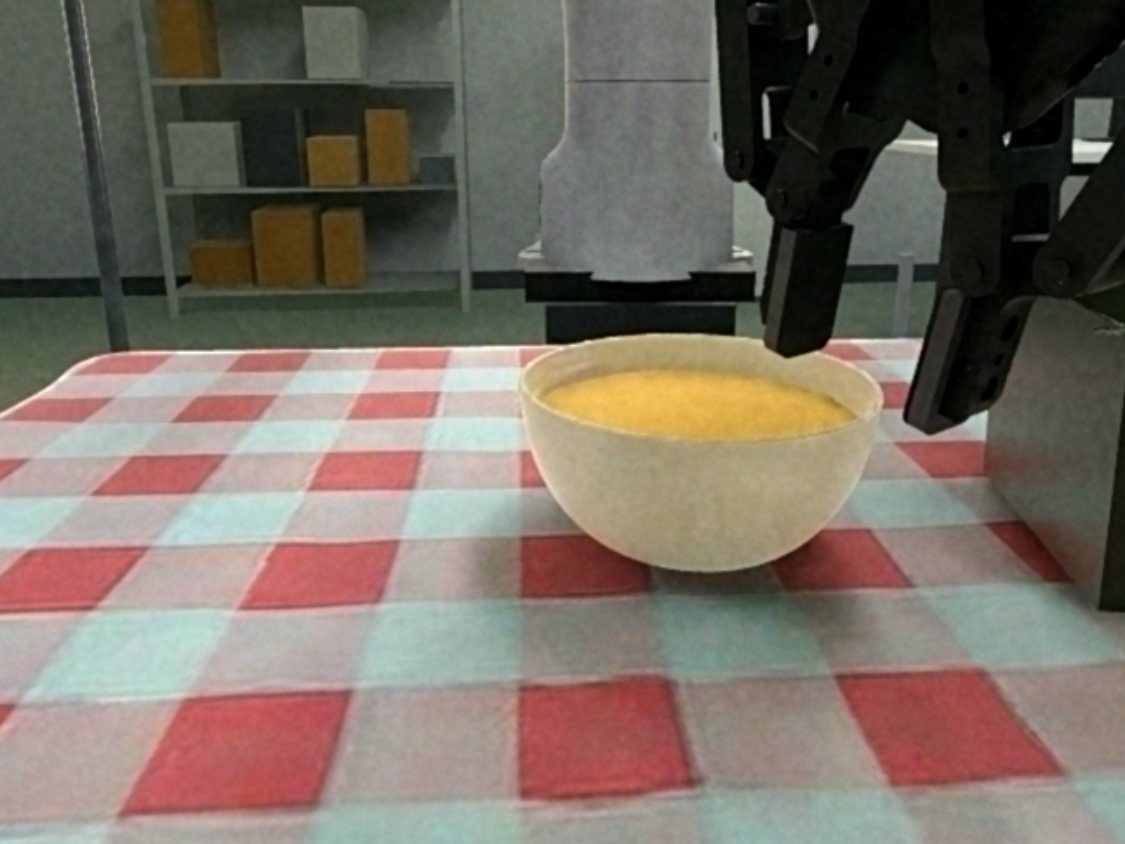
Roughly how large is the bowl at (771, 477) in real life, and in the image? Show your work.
Physical size ≈ 9.8 cm
Opposite edges: (532, 452), (868, 452)
Apparent size = 868 - 532 = 336 px
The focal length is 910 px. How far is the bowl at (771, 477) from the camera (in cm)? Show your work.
Depth = focal length * physical size / apparent size = 910 * 9.8 / 336 = 26.5 cm
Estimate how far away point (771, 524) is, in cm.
25.3
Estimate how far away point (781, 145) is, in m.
0.26
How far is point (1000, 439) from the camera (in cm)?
33.9
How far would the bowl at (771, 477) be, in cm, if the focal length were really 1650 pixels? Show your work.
Depth = focal length * physical size / apparent size = 1650 * 9.8 / 336 = 48.1 cm
